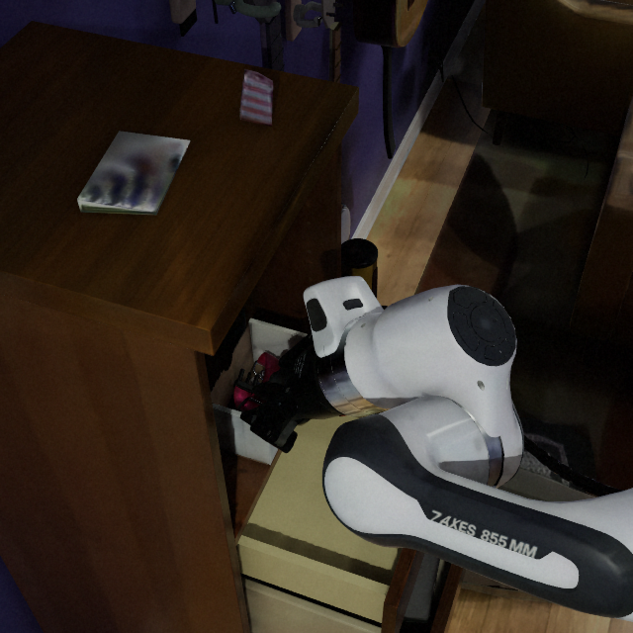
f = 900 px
| foreground pick, the point at (369,257) vs the thin rectangular stationery at (139,170) | thin rectangular stationery at (139,170) |
| the small striped packet at (249,104) depth value (cm) | 89.4 |
| the point at (40,453) camera range (cm) | 100.1 |
| greater camera distance (the point at (523,631), the point at (424,613)) | point at (523,631) |
| distance between the thin rectangular stationery at (139,170) and the small striped packet at (249,104) (cm) | 13.2 |
| estimated depth of the point at (363,445) (cm) | 67.6 |
| estimated depth of the point at (327,146) (cm) | 89.8 |
| camera depth of the point at (236,264) (cm) | 77.1 |
